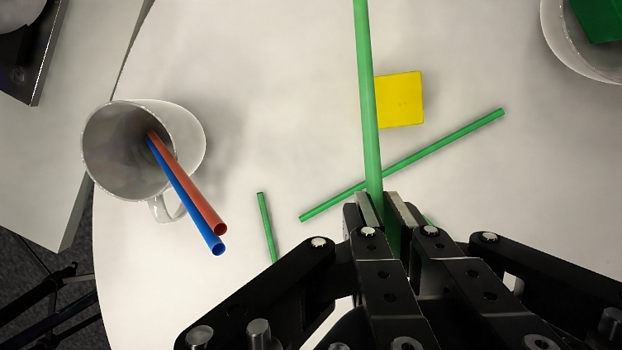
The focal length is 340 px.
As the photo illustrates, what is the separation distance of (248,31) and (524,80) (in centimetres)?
29.4

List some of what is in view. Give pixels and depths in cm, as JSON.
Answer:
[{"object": "red tube", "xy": [205, 204], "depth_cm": 21.8}, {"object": "green stick", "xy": [360, 7], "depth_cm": 18.0}]

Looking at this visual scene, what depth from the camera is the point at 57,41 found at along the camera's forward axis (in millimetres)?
391

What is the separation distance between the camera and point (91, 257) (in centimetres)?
131.3

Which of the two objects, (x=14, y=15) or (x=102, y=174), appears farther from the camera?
(x=14, y=15)

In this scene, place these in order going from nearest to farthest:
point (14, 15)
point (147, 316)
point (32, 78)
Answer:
point (14, 15) → point (32, 78) → point (147, 316)

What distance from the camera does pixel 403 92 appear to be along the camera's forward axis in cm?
32.2

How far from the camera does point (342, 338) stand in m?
0.080

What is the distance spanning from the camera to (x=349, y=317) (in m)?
0.087

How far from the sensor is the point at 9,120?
0.419 m

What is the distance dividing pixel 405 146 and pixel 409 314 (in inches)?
12.72

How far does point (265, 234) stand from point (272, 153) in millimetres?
102

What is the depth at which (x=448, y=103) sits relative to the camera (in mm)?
369

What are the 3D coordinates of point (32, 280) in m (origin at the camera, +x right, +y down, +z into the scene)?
(-1.098, 0.417, 1.362)

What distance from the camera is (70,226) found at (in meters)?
0.456

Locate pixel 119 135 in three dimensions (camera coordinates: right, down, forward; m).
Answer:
(-0.198, -0.041, 0.356)

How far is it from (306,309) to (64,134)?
43.3cm

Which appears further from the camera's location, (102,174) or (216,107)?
(216,107)
